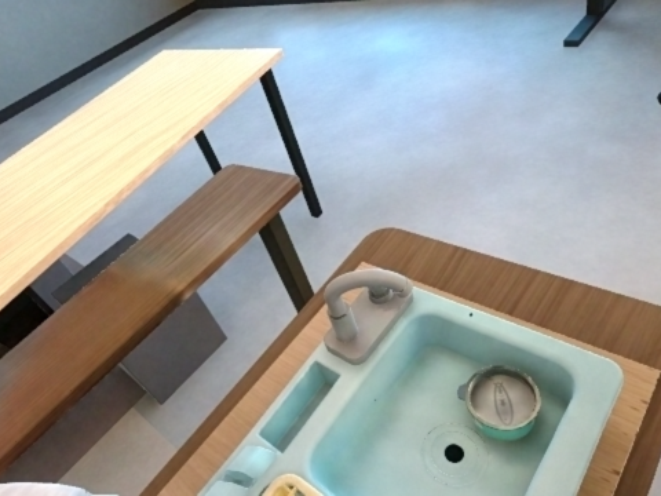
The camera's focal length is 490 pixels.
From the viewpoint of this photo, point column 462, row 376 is 51.9 cm away.
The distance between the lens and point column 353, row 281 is 45.1 cm.
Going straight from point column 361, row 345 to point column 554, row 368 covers 18.1 cm.
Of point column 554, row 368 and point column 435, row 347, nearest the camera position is point column 554, row 368.
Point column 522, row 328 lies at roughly 47.9 cm from the camera.
